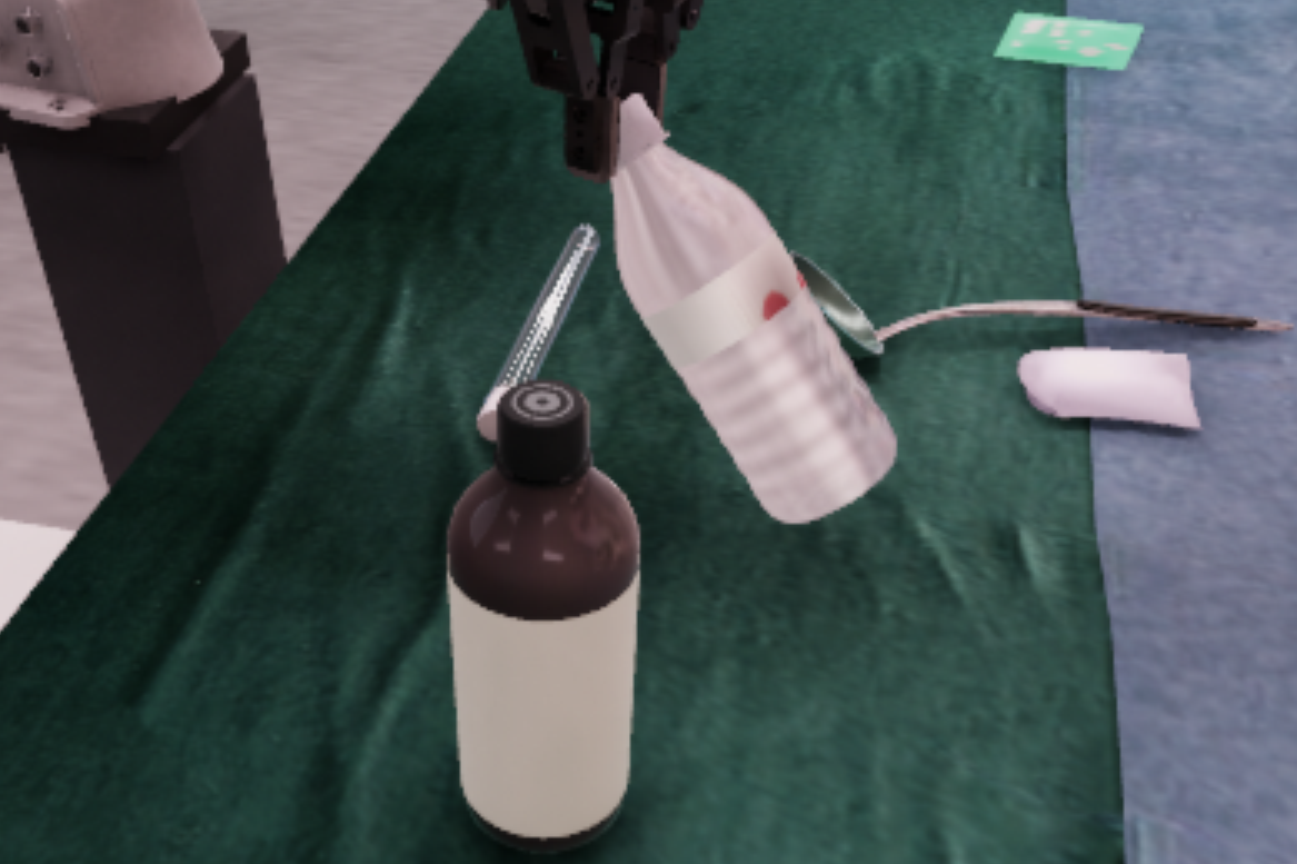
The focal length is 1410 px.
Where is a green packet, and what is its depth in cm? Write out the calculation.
Position in the image: (1035, 31)
Opposite edges: (1004, 34), (1133, 48)
Size in the image = √((1133 − 1004)² + (48 − 34)²) = 130 px
True size ≈ 10.0 cm
Distance = focal length × true size / size in the image = 1410 × 10.0 / 130 = 108.5 cm
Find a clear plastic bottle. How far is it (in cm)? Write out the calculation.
Position in the image: (668, 258)
Opposite edges: (634, 160), (852, 500)
Size in the image = √((852 − 634)² + (500 − 160)²) = 404 px
True size ≈ 17.1 cm
Distance = focal length × true size / size in the image = 1410 × 17.1 / 404 = 59.7 cm
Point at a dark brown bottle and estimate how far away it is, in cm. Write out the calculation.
Position in the image: (568, 778)
Opposite edges: (453, 660), (632, 660)
Size in the image = 632 − 453 = 179 px
True size ≈ 6.2 cm
Distance = focal length × true size / size in the image = 1410 × 6.2 / 179 = 48.8 cm
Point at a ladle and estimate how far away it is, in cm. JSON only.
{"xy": [851, 321], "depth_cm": 81.7}
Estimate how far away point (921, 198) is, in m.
0.939
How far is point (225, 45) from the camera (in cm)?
109.3
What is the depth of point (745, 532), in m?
0.685
